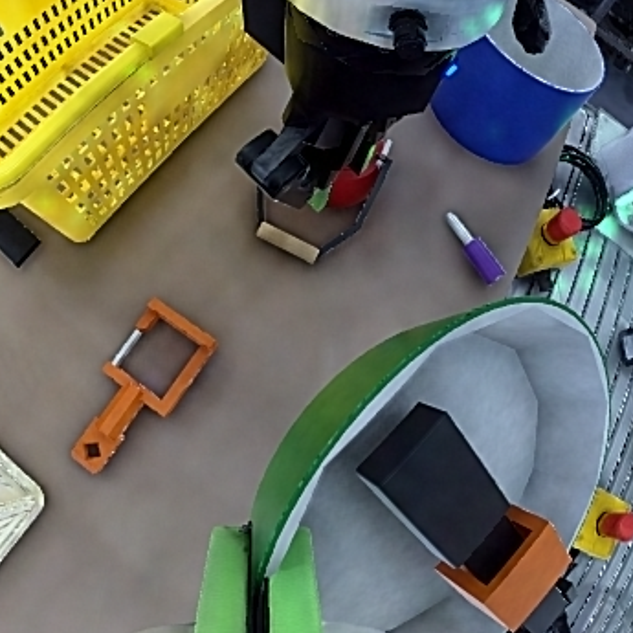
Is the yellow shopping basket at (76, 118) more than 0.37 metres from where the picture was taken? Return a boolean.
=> False
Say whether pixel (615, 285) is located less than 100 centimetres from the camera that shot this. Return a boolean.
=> True
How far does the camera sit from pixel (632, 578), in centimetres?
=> 51.8 centimetres
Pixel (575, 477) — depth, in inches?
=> 4.8 inches
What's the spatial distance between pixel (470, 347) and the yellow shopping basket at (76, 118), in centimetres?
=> 21.3 centimetres
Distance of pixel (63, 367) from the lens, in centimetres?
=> 35.6 centimetres
